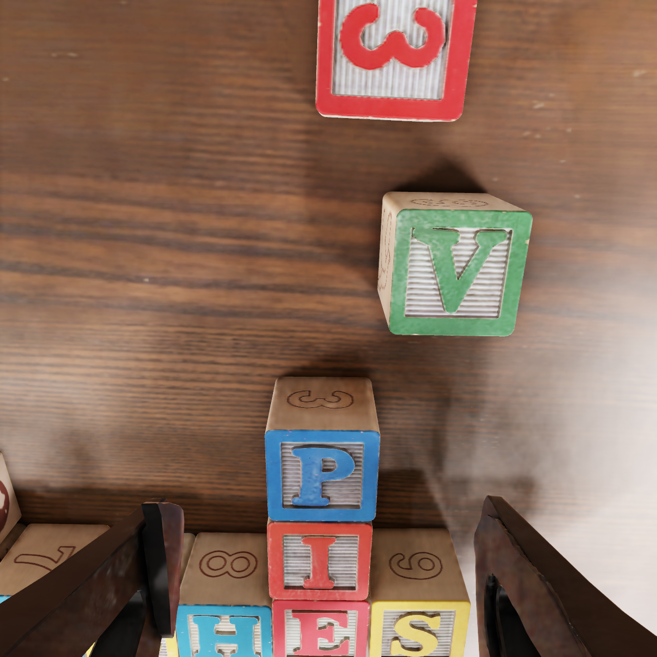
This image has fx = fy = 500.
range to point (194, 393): 16.0 cm.
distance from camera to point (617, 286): 14.7 cm.
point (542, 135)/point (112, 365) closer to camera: Point (542, 135).
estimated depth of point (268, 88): 12.7 cm.
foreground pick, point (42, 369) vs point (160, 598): Point (160, 598).
